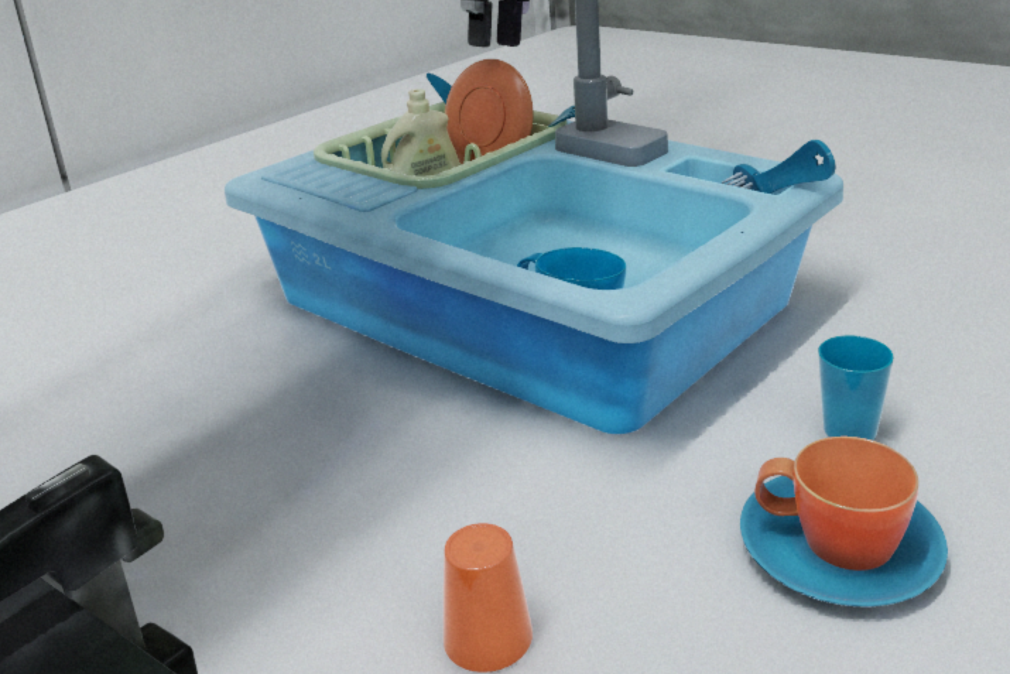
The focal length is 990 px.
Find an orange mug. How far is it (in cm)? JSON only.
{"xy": [846, 524], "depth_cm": 45.9}
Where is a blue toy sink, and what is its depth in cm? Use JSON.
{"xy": [612, 207], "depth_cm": 75.3}
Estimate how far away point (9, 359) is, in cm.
73.0
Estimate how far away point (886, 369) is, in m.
0.55
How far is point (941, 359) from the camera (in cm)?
65.5
